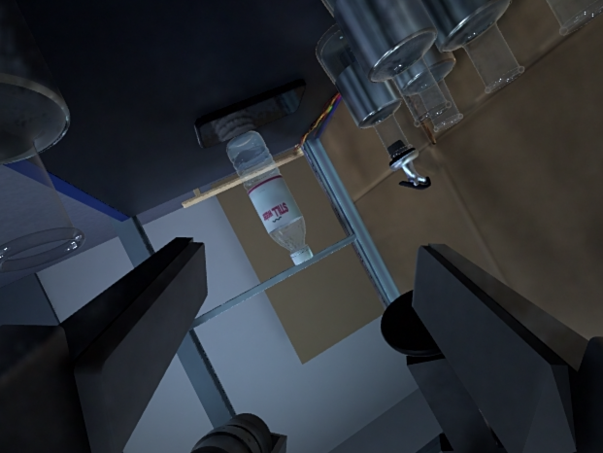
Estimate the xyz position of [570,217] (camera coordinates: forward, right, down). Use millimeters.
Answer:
(294, 245, -9)

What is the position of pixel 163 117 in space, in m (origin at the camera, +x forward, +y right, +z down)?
(0.351, -0.152, -0.120)

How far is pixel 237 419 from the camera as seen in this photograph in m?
0.407

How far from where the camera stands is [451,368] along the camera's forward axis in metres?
0.104

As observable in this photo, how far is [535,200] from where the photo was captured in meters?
0.318

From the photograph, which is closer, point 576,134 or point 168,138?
point 576,134

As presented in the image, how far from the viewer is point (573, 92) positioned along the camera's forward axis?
252 millimetres

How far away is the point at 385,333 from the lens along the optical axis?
11.7 centimetres

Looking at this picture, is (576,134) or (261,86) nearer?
(576,134)

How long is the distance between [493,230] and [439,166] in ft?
0.340

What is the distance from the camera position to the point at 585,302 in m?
0.316

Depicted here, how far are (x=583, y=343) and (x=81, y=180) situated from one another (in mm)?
469

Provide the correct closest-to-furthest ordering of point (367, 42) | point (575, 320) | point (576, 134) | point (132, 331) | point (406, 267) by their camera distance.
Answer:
point (132, 331) → point (367, 42) → point (576, 134) → point (575, 320) → point (406, 267)

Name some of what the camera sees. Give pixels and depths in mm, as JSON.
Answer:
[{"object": "clear plastic water bottle", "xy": [291, 222], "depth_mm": 480}]

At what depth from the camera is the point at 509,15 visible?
0.885ft

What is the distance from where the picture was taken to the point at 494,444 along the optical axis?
0.112 m

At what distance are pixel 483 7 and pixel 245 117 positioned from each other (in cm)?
28.2

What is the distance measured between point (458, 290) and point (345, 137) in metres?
0.581
